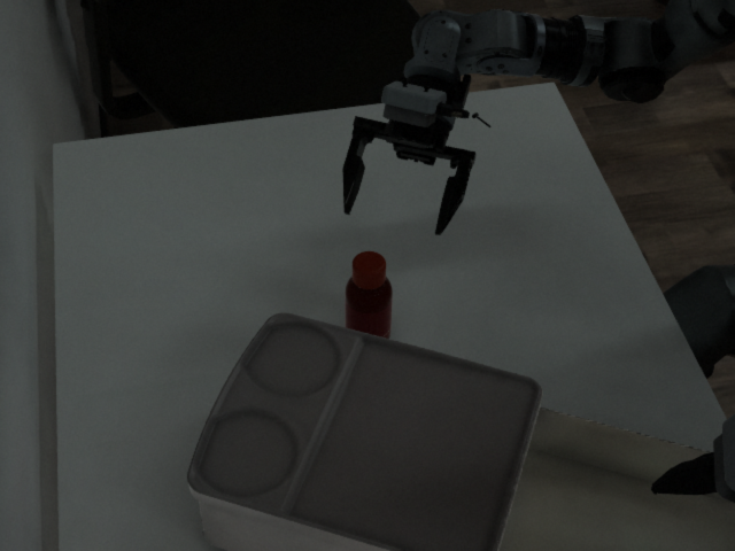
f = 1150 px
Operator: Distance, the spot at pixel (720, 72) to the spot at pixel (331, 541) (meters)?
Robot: 2.06 meters
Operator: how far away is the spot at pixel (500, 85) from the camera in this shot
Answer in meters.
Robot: 2.61 meters
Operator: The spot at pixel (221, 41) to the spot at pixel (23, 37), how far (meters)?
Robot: 0.61 meters
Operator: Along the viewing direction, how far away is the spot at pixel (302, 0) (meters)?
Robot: 2.06 meters
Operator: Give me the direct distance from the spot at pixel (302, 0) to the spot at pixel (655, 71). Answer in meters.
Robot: 1.09 meters
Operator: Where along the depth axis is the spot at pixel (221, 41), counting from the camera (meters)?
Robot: 1.98 meters
